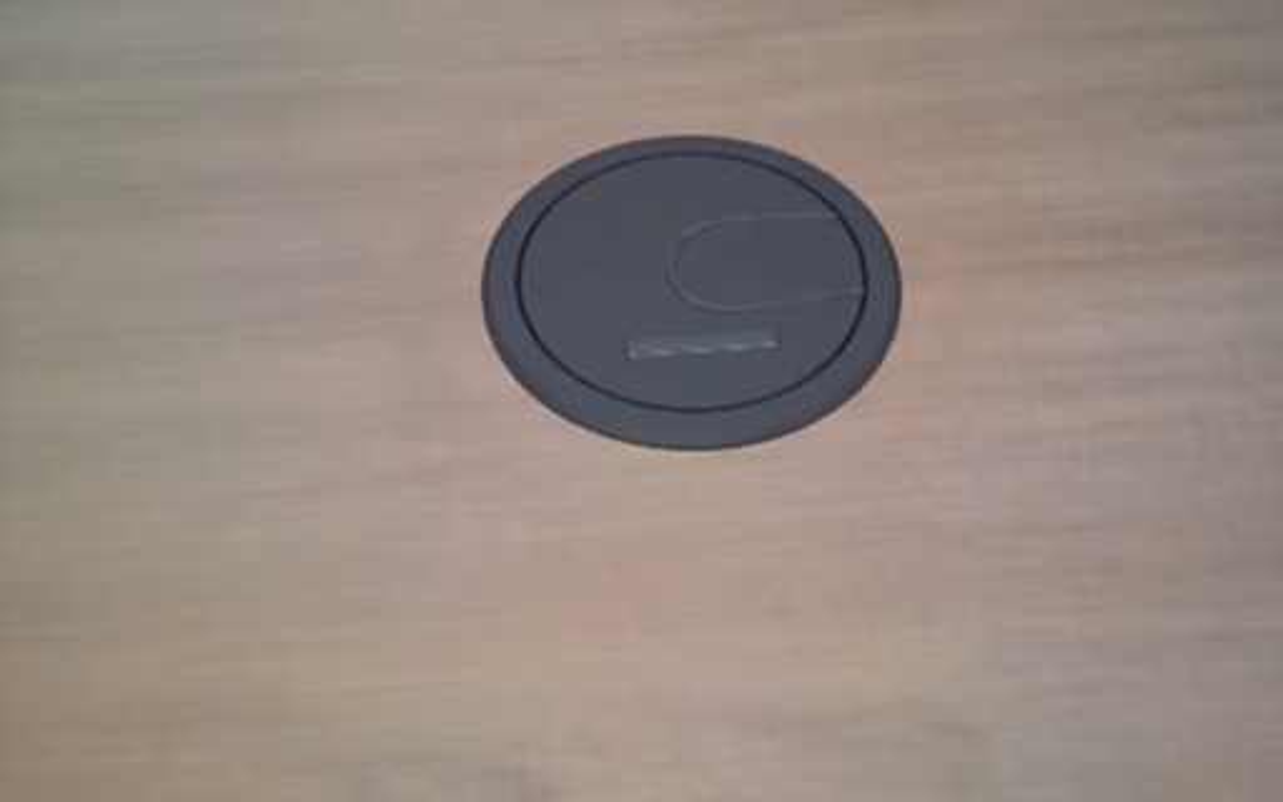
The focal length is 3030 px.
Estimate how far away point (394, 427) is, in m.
0.340
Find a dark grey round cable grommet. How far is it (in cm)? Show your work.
Location: (700, 254)
Edge pixels: (481, 293), (901, 293)
Size in the image = 901 - 481 = 420 px
Actual size ≈ 4.9 cm
Depth = focal length × actual size / size in the image = 3030 × 4.9 / 420 = 35.4 cm
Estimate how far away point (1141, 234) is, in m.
0.359
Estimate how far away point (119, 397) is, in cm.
34.3
